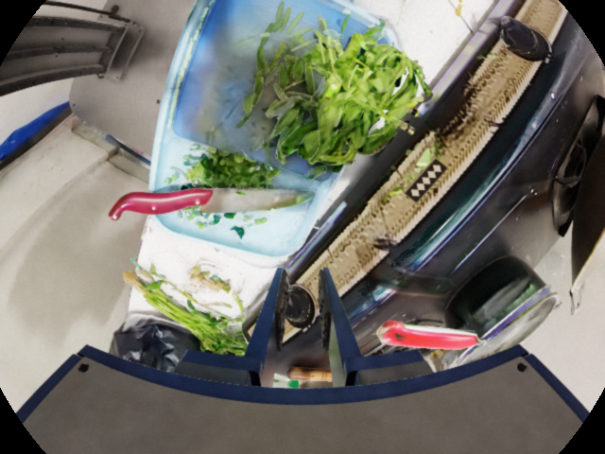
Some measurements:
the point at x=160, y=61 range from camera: 44.9 centimetres.
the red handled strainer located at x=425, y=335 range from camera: 15.5 centimetres.
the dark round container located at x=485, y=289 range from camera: 19.8 centimetres.
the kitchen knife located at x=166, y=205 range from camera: 22.3 centimetres.
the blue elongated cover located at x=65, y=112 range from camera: 48.8 centimetres.
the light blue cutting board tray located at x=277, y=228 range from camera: 29.8 centimetres.
